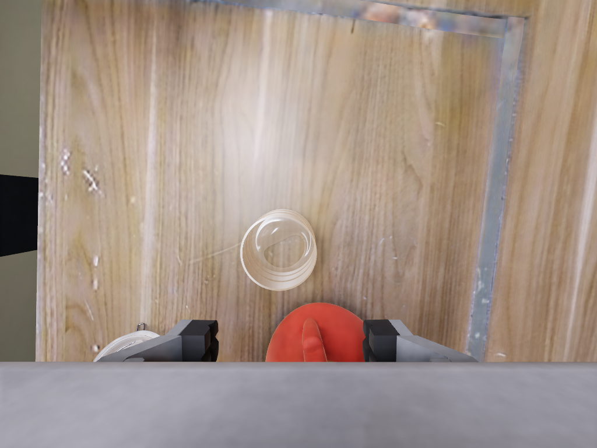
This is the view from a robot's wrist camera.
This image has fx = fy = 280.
In the plane normal to the approach direction, the tool must move to align with the spot at x=454, y=204 by 0.164m right and 0.054m up.
Relative to where the gripper currently aims, the spot at x=360, y=53 lies 0.064m right and 0.202m up.
In the tool frame, the spot at x=567, y=229 is offset from the fingertips by 0.283m right, 0.028m up and 0.177m forward.
The gripper's remaining advance to be level with the clear cup at x=273, y=278 is 0.137m.
